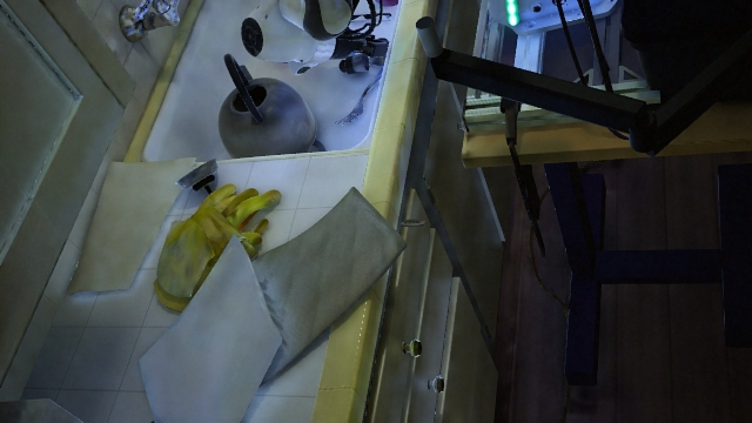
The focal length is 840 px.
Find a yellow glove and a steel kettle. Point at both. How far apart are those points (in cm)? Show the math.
Yellow glove: pixel (219, 220), depth ≈ 135.6 cm
Steel kettle: pixel (269, 108), depth ≈ 163.6 cm
Offset across the image ≈ 21.9 cm
Depth offset = 163.6 - 135.6 = 28.0 cm
Distance = √(offset across the image² + depth offset²) = √(21.9² + 28.0²) = 35.5 cm
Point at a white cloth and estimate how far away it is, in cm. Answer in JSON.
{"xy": [199, 347], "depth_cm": 124.4}
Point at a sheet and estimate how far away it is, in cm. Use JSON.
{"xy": [140, 220], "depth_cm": 147.5}
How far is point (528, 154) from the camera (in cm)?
128.6
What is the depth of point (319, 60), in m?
1.623
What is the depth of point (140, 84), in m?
1.663
